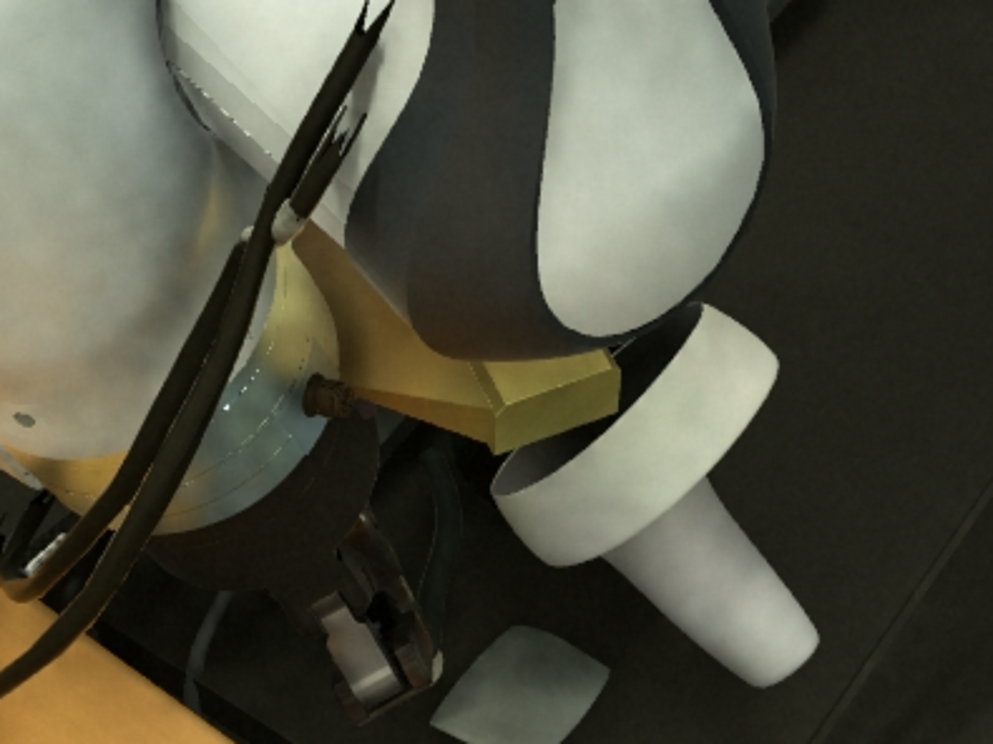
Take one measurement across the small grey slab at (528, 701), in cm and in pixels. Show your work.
Actual size ≈ 4.0 cm
Endpoints: (473, 665), (570, 729)
Apparent size = √((570 − 473)² + (729 − 665)²) = 116 px
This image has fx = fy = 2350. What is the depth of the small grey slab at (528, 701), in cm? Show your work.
Distance = focal length × actual size / apparent size = 2350 × 4.0 / 116 = 81.0 cm
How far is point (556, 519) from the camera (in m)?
0.67
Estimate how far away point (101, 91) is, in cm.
47.8
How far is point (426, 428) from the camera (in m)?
0.83
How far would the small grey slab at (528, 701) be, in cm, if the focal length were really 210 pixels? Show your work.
Distance = focal length × actual size / apparent size = 210 × 4.0 / 116 = 7.2 cm
